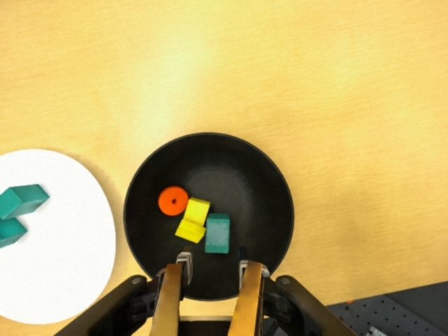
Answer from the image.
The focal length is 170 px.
- For the next grasp on the orange disc located at (181, 204), shift left or shift right?
- Left.
- For the next grasp on the spot at (327, 66), shift left or shift right?
- Right.
- For the next grasp on the spot at (311, 171), shift left or shift right?
- Right.
- For the next grasp on the yellow block located at (198, 208), shift left or shift right?
- Left.
- For the next grasp on the spot at (38, 57), shift left or shift right?
- Left.
- what's the forward distance to the orange disc located at (181, 204) from the fingertips along the gripper's pointing direction
- 60 mm.
- How far must the arm move sideways so the gripper is aligned with the green block located at (221, 229)?
- 5 mm to the right.
